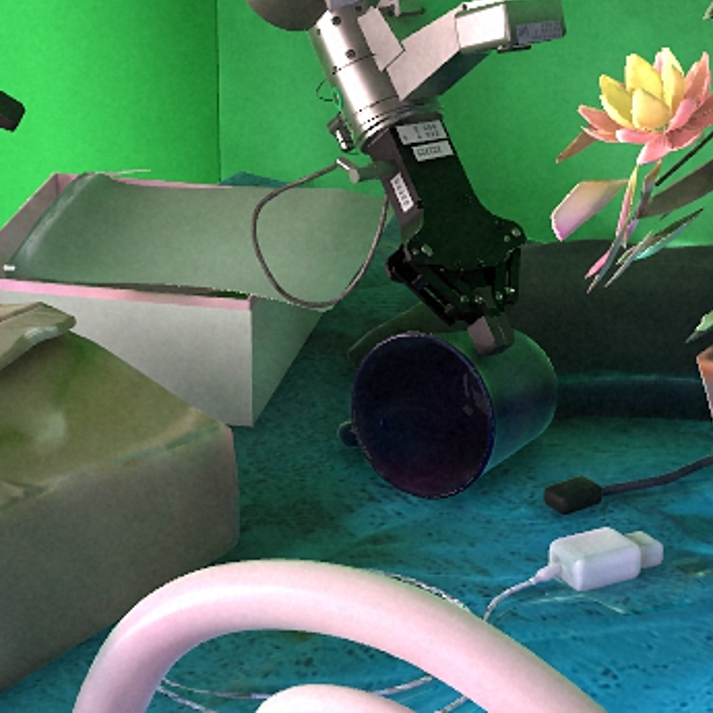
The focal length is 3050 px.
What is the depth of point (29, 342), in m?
1.685
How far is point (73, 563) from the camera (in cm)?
160.1
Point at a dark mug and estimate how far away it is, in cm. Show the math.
Position in the image: (445, 391)
Edge pixels: (366, 458), (527, 337)
Size in pixels = √((527 - 366)² + (458 - 337)²) = 201 px
True size ≈ 12.3 cm
Distance from the camera = focal length · true size / size in pixels = 3050 · 12.3 / 201 = 186.6 cm
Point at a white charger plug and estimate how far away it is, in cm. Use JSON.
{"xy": [581, 565], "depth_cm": 166.7}
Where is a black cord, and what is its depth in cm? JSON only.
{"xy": [565, 494], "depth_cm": 176.6}
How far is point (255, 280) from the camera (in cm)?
187.0
